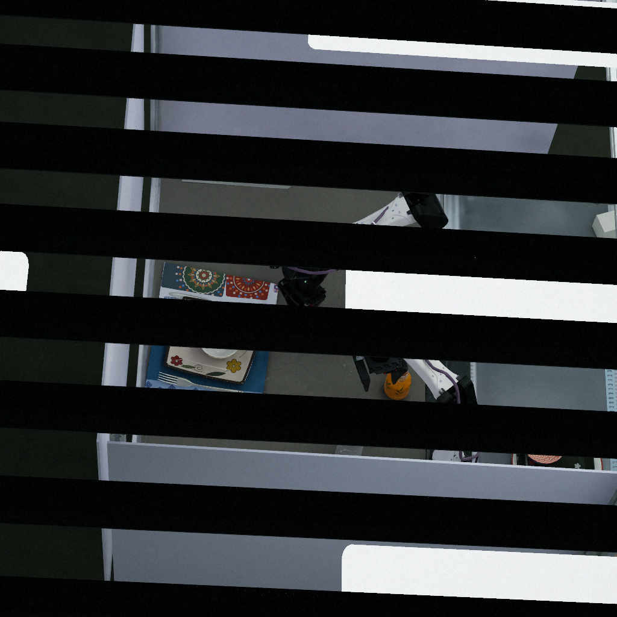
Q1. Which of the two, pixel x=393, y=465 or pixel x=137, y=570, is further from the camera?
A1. pixel x=137, y=570

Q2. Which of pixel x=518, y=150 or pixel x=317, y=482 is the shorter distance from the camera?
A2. pixel x=317, y=482

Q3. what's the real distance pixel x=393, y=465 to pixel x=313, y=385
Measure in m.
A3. 1.08

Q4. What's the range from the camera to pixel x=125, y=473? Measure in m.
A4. 3.73

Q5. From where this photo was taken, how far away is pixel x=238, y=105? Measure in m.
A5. 4.78

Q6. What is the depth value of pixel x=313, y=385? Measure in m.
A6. 4.71

